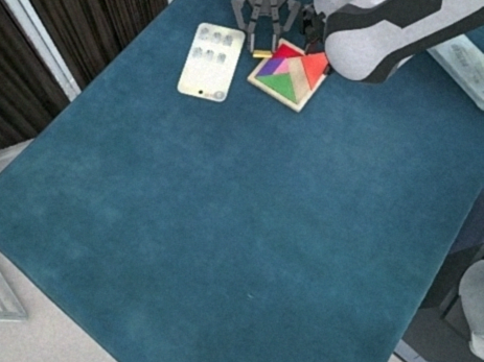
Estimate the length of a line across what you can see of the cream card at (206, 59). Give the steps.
Actual size ≈ 10.1 cm
Opposite edges: (188, 54), (235, 69)
Size in pixels = sqrt((235 - 188)^2 + (69 - 54)^2) = 49 px
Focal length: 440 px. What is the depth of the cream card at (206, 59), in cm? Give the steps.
Depth = focal length * actual size / size in pixels = 440 * 10.1 / 49 = 90.7 cm
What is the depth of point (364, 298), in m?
0.701
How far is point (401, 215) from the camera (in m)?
0.754
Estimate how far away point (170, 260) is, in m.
0.730
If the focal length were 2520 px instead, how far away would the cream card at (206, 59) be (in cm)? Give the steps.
Depth = focal length * actual size / size in pixels = 2520 * 10.1 / 49 = 519.4 cm
